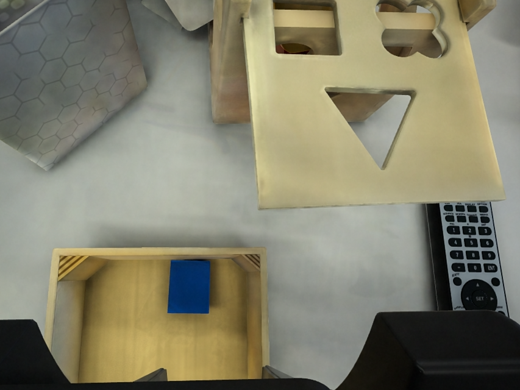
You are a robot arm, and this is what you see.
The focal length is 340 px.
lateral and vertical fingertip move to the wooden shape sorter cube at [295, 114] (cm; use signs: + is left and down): [-4.1, -10.1]
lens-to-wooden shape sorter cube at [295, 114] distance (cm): 16.7
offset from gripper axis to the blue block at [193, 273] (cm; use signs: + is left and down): [1.6, 2.2]
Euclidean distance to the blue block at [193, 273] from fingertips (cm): 10.9
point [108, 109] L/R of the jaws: left
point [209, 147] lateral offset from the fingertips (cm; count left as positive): 0.4
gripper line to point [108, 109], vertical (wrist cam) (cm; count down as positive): -8.6
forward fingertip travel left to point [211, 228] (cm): 14.3
